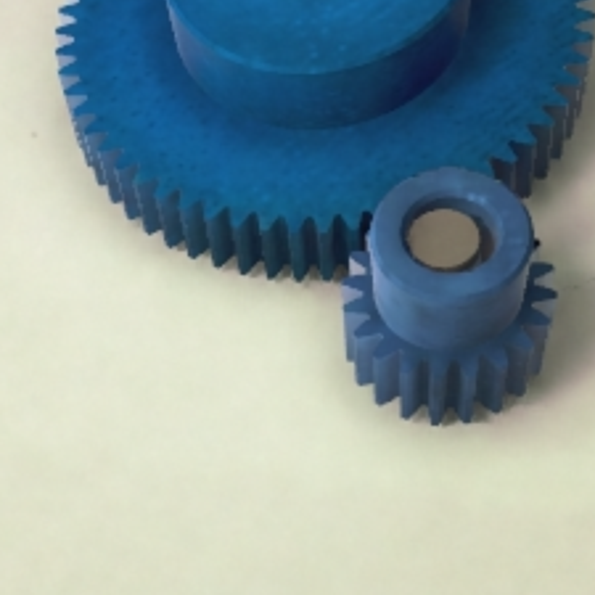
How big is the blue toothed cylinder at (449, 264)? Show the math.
Physical span ≈ 2.5 cm
Edges: (449, 169), (449, 407)
Span in pixels = 407 - 169 = 238 px
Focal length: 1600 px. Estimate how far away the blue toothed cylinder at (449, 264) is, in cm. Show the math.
Depth = focal length × physical span / span in pixels = 1600 × 2.5 / 238 = 16.8 cm
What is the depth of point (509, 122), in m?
0.176
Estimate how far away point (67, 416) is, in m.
0.178
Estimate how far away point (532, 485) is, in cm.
16.7
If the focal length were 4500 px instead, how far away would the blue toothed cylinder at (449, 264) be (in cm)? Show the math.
Depth = focal length × physical span / span in pixels = 4500 × 2.5 / 238 = 47.3 cm
